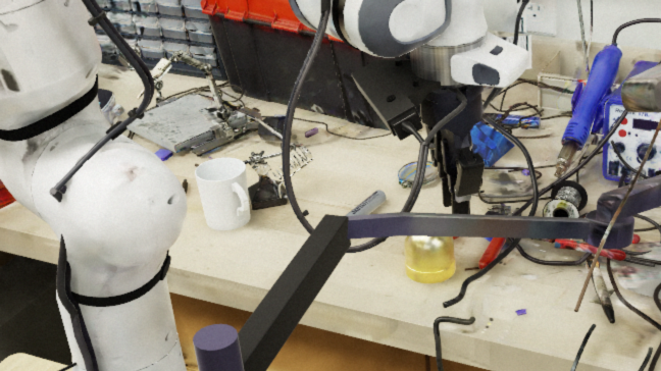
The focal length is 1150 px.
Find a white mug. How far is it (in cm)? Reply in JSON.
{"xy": [217, 179], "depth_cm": 167.6}
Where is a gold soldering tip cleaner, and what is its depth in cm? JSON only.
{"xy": [414, 276], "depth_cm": 150.2}
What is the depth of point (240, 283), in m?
1.536
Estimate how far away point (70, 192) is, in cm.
101.1
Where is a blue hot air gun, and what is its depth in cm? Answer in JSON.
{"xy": [606, 61], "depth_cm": 168.5}
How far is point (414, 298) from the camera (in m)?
1.478
